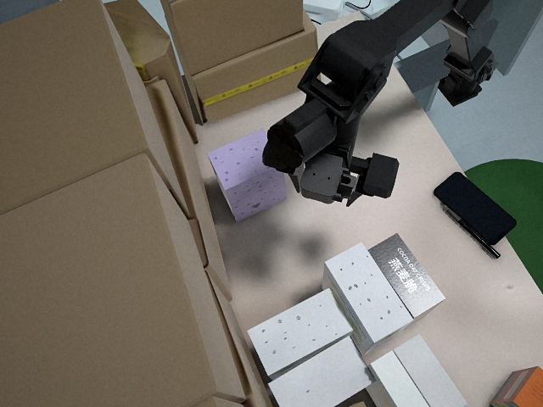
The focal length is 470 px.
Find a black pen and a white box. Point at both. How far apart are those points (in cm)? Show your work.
Black pen: at (490, 249), depth ~ 86.6 cm
White box: at (363, 292), depth ~ 69.9 cm
Difference in the image plane ~ 26.9 cm
Depth difference = 86.6 - 69.9 = 16.7 cm
Total distance = sqrt(difference in the image plane**2 + depth difference**2) = sqrt(26.9**2 + 16.7**2) = 31.7 cm
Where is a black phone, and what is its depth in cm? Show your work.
Position in the image: (467, 205)
Edges: (444, 180), (505, 234)
Size in pixels = sqrt((505 - 444)**2 + (234 - 180)**2) = 81 px
Physical size ~ 14.9 cm
Distance = focal length * physical size / size in pixels = 470 * 14.9 / 81 = 86.5 cm
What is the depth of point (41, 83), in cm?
56.3
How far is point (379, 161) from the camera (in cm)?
65.4
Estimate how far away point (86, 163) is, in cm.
51.2
